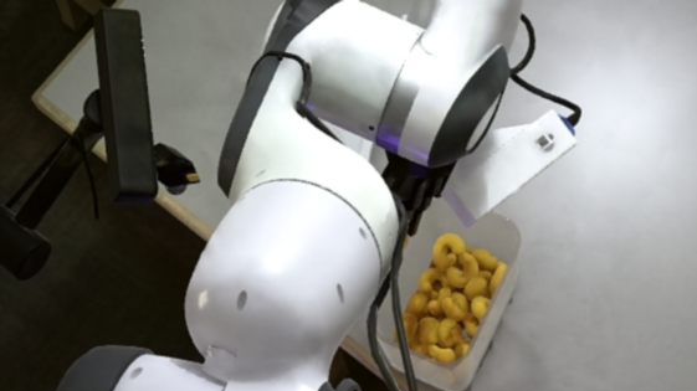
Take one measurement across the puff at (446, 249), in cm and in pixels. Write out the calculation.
Real span ≈ 3.8 cm
Edges: (435, 265), (457, 236)
Span in pixels = √((457 − 435)² + (265 − 236)²) = 36 px
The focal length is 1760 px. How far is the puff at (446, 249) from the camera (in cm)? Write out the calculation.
Depth = focal length × real span / span in pixels = 1760 × 3.8 / 36 = 185.8 cm
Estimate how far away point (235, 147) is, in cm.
119.3
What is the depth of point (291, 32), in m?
1.309
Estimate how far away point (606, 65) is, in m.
1.862
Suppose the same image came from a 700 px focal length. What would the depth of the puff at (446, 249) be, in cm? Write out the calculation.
Depth = focal length × real span / span in pixels = 700 × 3.8 / 36 = 73.9 cm
